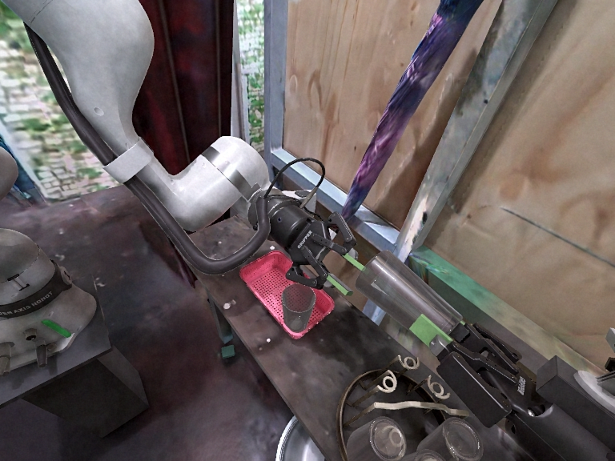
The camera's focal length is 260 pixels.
Am I right that the surface at (323,49) is closer to the camera than the purple umbrella at pixel (383,139), or not? True or false?
Answer: False
For this image, determine the depth of the surface at (387,197). In metres, please. Number only.
Answer: 0.677
Would you say the surface at (211,196) or the surface at (162,269) is farther from the camera?
Answer: surface at (162,269)
Can you tell how far the surface at (169,196) is from the camera (metres)? Number only.
Answer: 0.396
